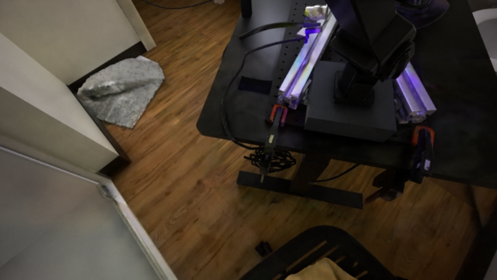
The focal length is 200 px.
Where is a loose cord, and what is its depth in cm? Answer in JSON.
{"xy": [284, 26], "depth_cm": 45.2}
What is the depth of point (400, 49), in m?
0.235
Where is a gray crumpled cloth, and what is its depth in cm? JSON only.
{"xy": [131, 77], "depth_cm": 147.2}
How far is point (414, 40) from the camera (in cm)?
47.4
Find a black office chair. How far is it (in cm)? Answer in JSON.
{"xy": [274, 261], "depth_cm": 53.1}
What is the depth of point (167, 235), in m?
1.035
